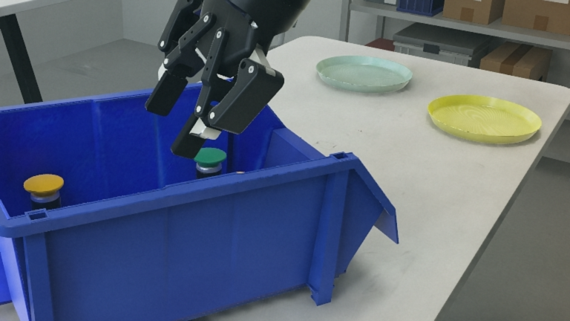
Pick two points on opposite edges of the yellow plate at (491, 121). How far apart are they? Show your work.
Actual size ≈ 18.5 cm
Edge pixels: (428, 111), (540, 127)
Size in pixels = √((540 - 428)² + (127 - 111)²) = 113 px
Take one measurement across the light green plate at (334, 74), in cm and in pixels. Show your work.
Actual size ≈ 18.4 cm
Edge pixels: (316, 70), (411, 78)
Size in pixels = √((411 - 316)² + (78 - 70)²) = 95 px
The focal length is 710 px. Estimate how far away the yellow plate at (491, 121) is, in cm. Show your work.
Depth = focal length · actual size / size in pixels = 710 · 18.5 / 113 = 116.2 cm
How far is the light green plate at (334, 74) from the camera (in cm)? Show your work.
Depth = focal length · actual size / size in pixels = 710 · 18.4 / 95 = 137.5 cm
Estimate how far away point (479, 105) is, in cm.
128.6
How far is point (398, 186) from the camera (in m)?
0.984
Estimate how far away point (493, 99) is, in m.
1.283
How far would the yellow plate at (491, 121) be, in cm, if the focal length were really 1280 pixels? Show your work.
Depth = focal length · actual size / size in pixels = 1280 · 18.5 / 113 = 209.6 cm
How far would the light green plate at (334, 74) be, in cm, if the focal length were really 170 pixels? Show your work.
Depth = focal length · actual size / size in pixels = 170 · 18.4 / 95 = 32.9 cm
